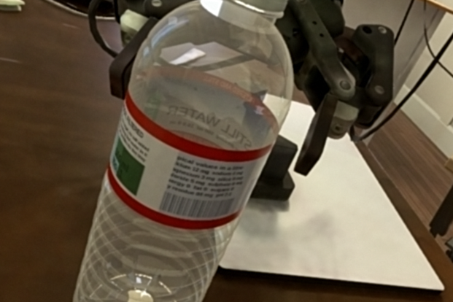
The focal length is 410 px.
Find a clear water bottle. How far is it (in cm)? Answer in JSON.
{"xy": [183, 95], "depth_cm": 13.4}
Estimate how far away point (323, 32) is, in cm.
21.3
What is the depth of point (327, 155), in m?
0.464
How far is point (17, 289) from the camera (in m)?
0.212
